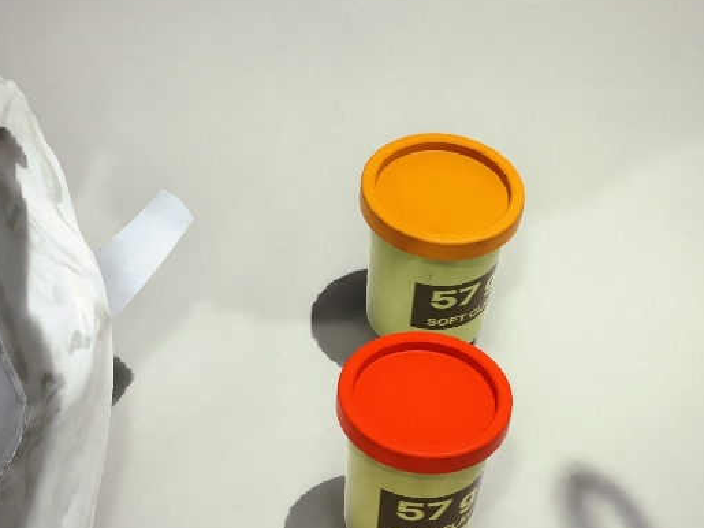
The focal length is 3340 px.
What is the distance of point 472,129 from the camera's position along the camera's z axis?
1.130 metres

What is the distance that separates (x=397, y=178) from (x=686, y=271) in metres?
0.115

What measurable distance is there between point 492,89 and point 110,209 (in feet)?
0.482

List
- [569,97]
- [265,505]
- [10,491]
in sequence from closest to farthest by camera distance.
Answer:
[10,491] → [265,505] → [569,97]

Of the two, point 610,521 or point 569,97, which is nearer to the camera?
point 610,521

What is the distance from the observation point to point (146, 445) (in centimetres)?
101.0

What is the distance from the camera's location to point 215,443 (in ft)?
3.324

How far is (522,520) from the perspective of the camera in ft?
3.285

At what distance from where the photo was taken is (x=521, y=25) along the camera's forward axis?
1172 millimetres

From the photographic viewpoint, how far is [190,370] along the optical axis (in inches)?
40.75

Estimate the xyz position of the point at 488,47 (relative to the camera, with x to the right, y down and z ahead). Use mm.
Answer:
(48, -75, 1162)

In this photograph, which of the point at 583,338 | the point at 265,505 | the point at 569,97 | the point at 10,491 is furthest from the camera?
the point at 569,97

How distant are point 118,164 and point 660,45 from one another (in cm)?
20.3

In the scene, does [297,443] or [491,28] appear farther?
[491,28]

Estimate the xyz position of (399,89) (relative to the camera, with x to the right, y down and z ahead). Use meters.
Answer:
(0.016, -0.060, 1.141)

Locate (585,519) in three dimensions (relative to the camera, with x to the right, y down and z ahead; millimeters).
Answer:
(70, 77, 1004)

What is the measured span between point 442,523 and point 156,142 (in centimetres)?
20.4

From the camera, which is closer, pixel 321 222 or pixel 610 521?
pixel 610 521

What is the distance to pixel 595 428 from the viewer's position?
1.032 m

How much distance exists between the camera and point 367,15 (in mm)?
1169

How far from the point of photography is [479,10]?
46.32 inches

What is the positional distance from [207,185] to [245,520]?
14.8 cm

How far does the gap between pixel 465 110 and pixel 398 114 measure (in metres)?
0.023
